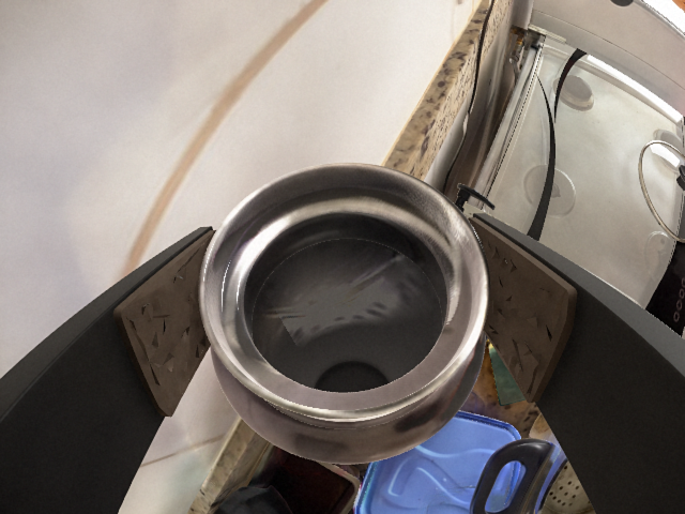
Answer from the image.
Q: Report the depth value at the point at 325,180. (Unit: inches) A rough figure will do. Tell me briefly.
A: 3 inches, roughly.
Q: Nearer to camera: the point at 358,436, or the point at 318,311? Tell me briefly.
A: The closer one is the point at 358,436.
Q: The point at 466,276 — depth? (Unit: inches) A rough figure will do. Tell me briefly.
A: About 3 inches.
